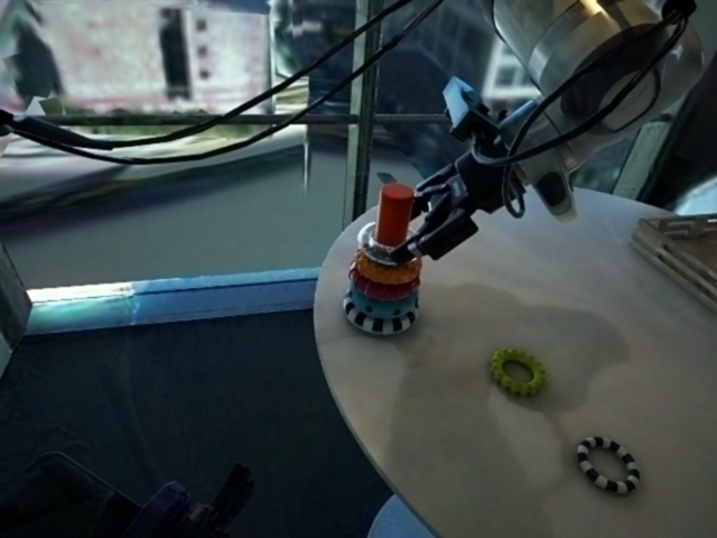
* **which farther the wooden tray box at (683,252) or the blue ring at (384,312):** the wooden tray box
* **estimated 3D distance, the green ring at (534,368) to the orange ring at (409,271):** 7.9 inches
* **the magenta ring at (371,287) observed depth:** 22.3 inches
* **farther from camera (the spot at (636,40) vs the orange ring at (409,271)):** the orange ring at (409,271)
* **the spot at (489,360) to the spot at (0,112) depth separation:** 15.2 inches
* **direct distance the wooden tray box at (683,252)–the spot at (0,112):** 35.0 inches
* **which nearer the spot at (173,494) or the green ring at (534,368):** the spot at (173,494)
